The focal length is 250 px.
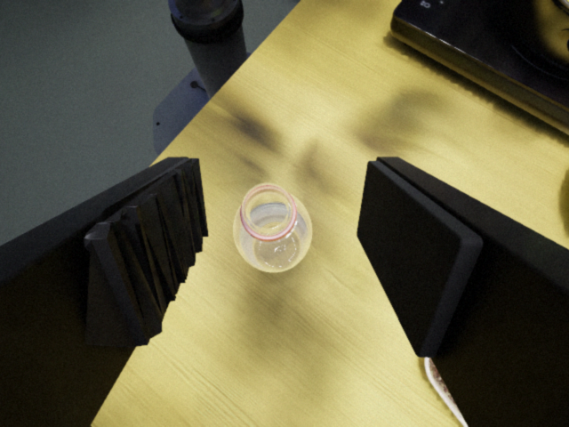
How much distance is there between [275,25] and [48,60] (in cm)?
124.3

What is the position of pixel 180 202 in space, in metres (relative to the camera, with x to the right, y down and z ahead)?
(-0.028, -0.003, 0.065)

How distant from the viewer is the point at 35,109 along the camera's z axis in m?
1.231

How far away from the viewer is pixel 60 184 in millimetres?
1138

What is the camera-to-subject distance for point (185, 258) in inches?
2.71

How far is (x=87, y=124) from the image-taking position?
1.212m

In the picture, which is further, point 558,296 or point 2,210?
point 2,210

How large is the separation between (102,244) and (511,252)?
0.056 m

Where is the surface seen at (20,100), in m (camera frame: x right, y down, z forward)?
(-1.369, -0.582, 1.242)

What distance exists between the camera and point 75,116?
4.013 feet

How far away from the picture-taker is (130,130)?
1.206 m

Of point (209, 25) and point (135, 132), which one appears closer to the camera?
point (209, 25)

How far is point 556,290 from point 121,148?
145.8cm

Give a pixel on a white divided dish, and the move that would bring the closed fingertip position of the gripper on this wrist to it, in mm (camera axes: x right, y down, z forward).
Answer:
(427, 366), offset (169, 184, 211)

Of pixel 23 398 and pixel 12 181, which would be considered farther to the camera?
pixel 12 181

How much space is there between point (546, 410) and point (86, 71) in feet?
6.009

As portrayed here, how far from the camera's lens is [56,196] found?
3.690ft

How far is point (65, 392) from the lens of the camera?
3.3 centimetres

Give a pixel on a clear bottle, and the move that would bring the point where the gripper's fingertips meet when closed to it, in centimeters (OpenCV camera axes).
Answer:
(270, 219), offset (-1.6, 1.1, 21.4)
